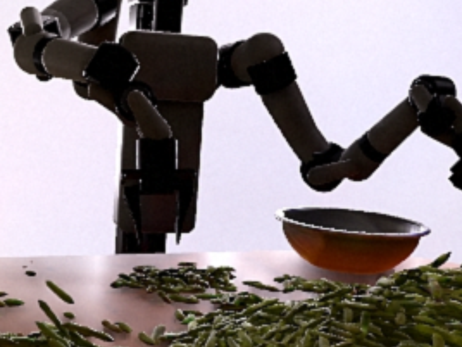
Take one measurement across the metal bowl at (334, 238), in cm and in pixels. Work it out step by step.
True span ≈ 20.3 cm
Endpoints: (284, 233), (416, 248)
Span in pixels = √((416 − 284)² + (248 − 233)²) = 133 px
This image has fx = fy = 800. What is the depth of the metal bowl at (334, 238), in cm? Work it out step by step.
Distance from the camera = focal length × true span ÷ span in pixels = 800 × 20.3 ÷ 133 = 122.1 cm
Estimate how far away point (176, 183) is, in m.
1.09
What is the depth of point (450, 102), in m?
1.36
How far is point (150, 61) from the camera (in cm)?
159.1
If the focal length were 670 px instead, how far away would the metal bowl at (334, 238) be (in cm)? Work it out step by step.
Distance from the camera = focal length × true span ÷ span in pixels = 670 × 20.3 ÷ 133 = 102.3 cm
